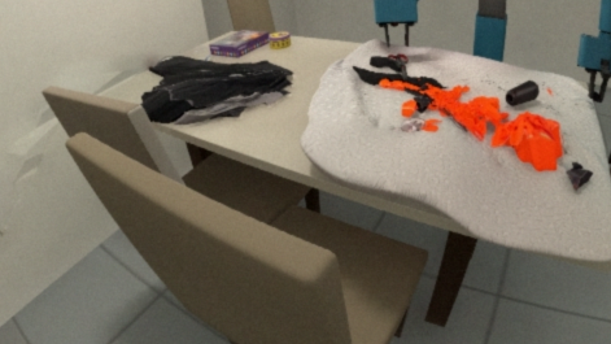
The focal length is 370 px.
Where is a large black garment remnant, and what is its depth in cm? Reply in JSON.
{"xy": [161, 103], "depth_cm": 107.4}
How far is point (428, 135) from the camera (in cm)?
75.9
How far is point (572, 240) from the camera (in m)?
0.511
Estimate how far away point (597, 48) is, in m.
0.729
